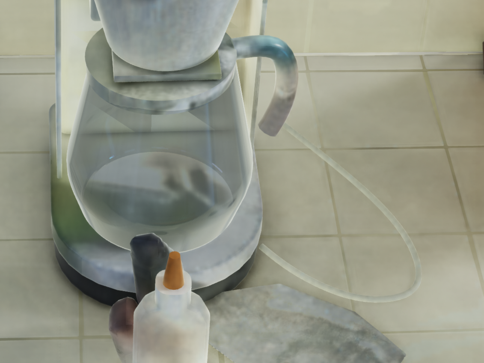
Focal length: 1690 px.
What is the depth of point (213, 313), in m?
1.350
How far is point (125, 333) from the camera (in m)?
1.282
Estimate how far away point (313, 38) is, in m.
1.609
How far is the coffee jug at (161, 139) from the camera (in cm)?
132.4
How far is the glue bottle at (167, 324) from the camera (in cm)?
124.5
